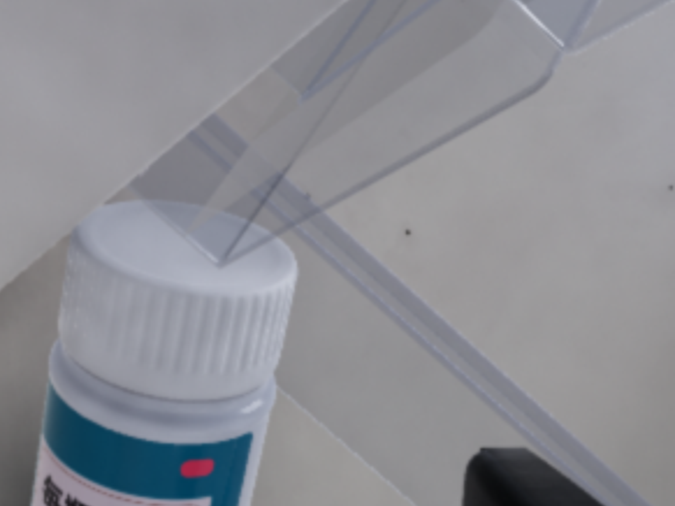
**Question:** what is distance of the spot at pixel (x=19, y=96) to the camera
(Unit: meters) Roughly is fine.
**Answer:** 0.17m

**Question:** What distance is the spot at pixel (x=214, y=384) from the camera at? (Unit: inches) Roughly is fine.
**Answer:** 8in

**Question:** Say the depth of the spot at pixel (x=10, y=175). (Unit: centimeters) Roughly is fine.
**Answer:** 19cm

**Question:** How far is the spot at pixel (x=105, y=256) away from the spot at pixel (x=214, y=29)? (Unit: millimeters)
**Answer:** 56mm

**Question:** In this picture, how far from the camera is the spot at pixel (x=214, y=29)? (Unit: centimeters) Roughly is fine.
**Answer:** 15cm

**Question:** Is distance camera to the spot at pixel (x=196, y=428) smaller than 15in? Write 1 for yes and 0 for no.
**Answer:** 1

